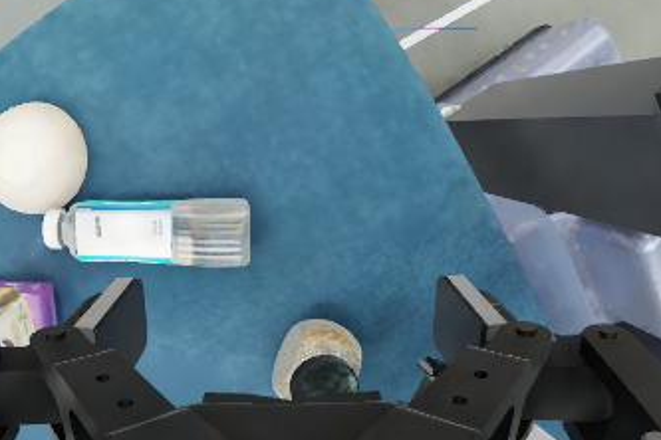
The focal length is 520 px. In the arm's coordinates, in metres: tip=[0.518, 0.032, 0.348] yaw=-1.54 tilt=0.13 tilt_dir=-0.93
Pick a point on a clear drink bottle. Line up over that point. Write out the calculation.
Clear drink bottle: at (203, 238)
Going straight down, the gripper lands at: (249, 182)
Offset right in the image ≈ -0.043 m
Offset up in the image ≈ -0.045 m
Image right, in the arm's axes = (cos(yaw), sin(yaw)) = (cos(-1.54), sin(-1.54)) = (0.031, -1.000)
Image up, in the arm's axes = (-sin(yaw), cos(yaw)) = (1.000, 0.031)
Move = offset right × image right + offset up × image up = -0.043 × (0.031, -1.000) + (-0.045) × (1.000, 0.031) = (-0.046, 0.042) m
Target = tip + move = (0.518, 0.032) + (-0.046, 0.042) = (0.472, 0.074) m
Distance to move = √((-0.046)² + 0.042²) = 0.062 m
Lined up to begin with (within 0.02 m)? 0.062 ≥ 0.02, so no
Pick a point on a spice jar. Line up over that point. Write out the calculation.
Spice jar: at (320, 337)
Going straight down, the gripper lands at: (249, 182)
Offset right in the image ≈ 0.063 m
Offset up in the image ≈ -0.143 m
Image right, in the arm's axes = (cos(yaw), sin(yaw)) = (cos(-1.54), sin(-1.54)) = (0.031, -1.000)
Image up, in the arm's axes = (-sin(yaw), cos(yaw)) = (1.000, 0.031)
Move = offset right × image right + offset up × image up = 0.063 × (0.031, -1.000) + (-0.143) × (1.000, 0.031) = (-0.141, -0.067) m
Target = tip + move = (0.518, 0.032) + (-0.141, -0.067) = (0.377, -0.035) m
Distance to move = √((-0.141)² + (-0.067)²) = 0.156 m
Lined up to begin with (within 0.02 m)? 0.156 ≥ 0.02, so no
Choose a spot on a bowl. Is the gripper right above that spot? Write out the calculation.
Bowl: at (48, 165)
Going straight down, the gripper lands at: (249, 182)
Offset right in the image ≈ -0.188 m
Offset up in the image ≈ 0.022 m
Image right, in the arm's axes = (cos(yaw), sin(yaw)) = (cos(-1.54), sin(-1.54)) = (0.031, -1.000)
Image up, in the arm's axes = (-sin(yaw), cos(yaw)) = (1.000, 0.031)
Move = offset right × image right + offset up × image up = -0.188 × (0.031, -1.000) + 0.022 × (1.000, 0.031) = (0.016, 0.189) m
Target = tip + move = (0.518, 0.032) + (0.016, 0.189) = (0.534, 0.221) m
Distance to move = √(0.016² + 0.189²) = 0.190 m
Lined up (within 0.02 m)? 0.190 ≥ 0.02, so no
